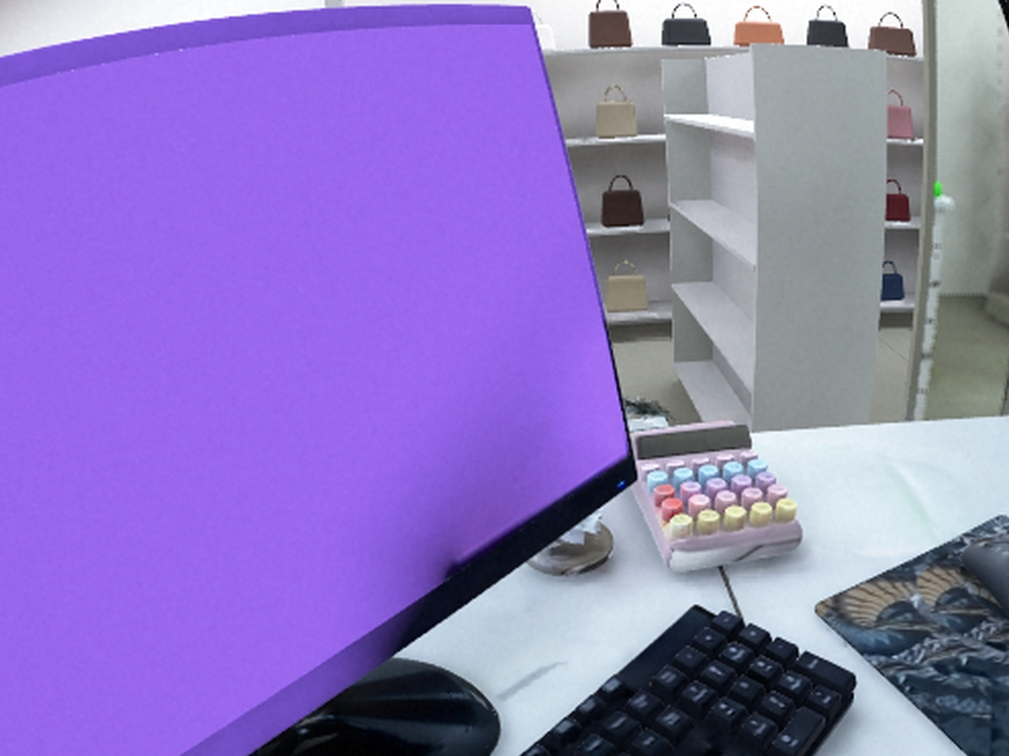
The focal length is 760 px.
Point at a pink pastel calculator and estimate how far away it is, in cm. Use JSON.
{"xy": [717, 509], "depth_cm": 55.1}
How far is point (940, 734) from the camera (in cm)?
37.3
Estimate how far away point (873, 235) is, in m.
1.95
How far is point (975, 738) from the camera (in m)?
0.36
